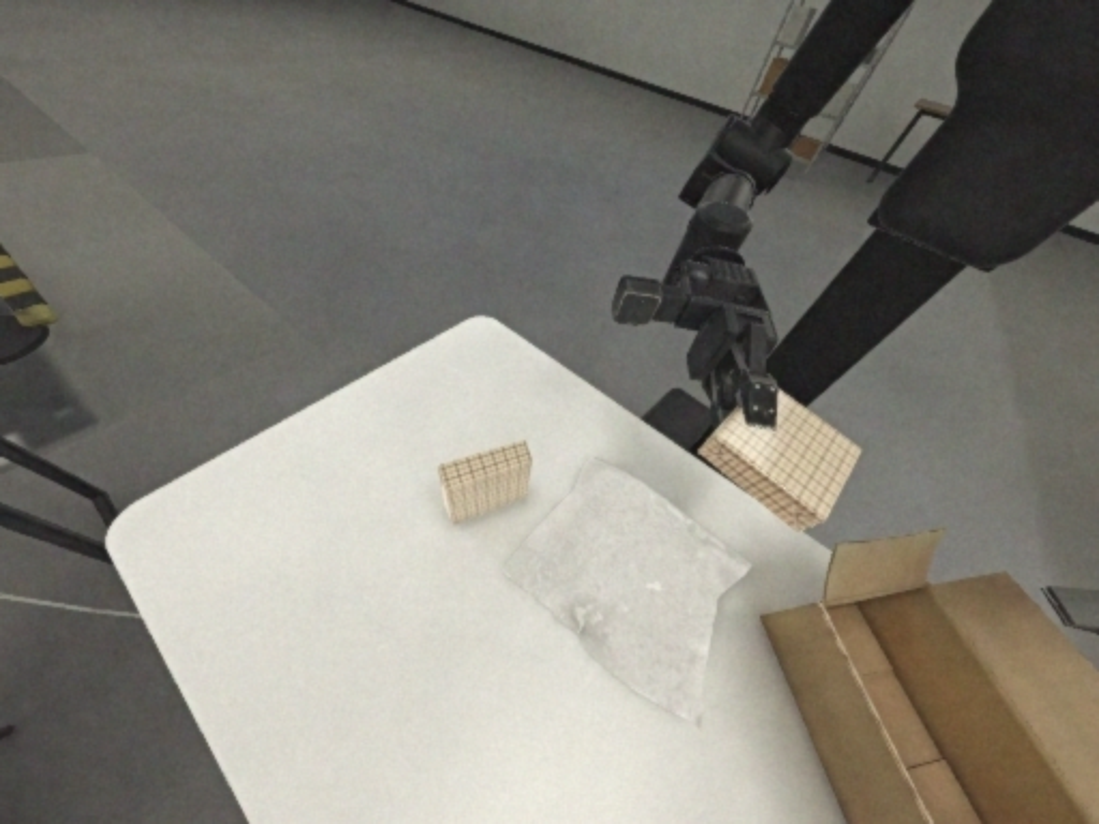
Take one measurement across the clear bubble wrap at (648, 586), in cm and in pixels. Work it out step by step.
Physical size: about 21.4 cm
Opposite edges: (595, 658), (697, 521)
Apparent size = sqrt((697 - 595)^2 + (658 - 521)^2) = 171 px
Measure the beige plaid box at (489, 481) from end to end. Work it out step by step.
Physical size: about 9.9 cm
Opposite edges: (444, 495), (529, 470)
Apparent size = sqrt((529 - 444)^2 + (495 - 470)^2) = 89 px
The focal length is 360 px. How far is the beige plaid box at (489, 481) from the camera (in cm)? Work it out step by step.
Depth = focal length * physical size / apparent size = 360 * 9.9 / 89 = 40.0 cm
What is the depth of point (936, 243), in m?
0.486
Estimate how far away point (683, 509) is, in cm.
50.8
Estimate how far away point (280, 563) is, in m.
0.403
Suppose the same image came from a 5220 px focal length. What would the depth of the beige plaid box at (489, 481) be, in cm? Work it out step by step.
Depth = focal length * physical size / apparent size = 5220 * 9.9 / 89 = 580.7 cm
